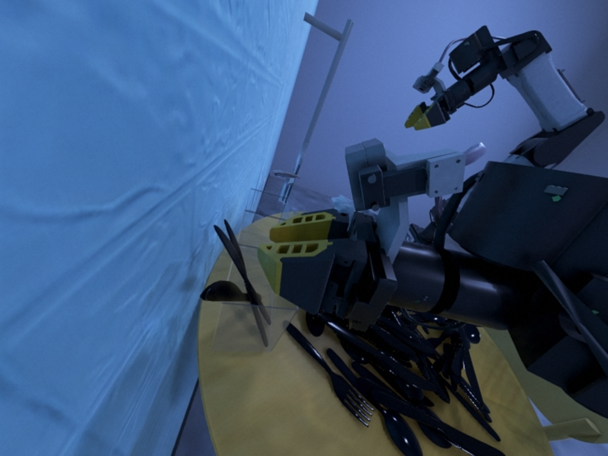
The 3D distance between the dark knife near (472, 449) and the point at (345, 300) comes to 26.1 cm.
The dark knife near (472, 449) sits 21.1 cm from the camera.
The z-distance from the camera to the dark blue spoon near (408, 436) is 20.6 cm.
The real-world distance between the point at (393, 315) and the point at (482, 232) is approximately 25.9 cm.
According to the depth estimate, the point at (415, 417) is 21.9 cm from the camera.
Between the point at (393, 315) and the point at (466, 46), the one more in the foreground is the point at (393, 315).
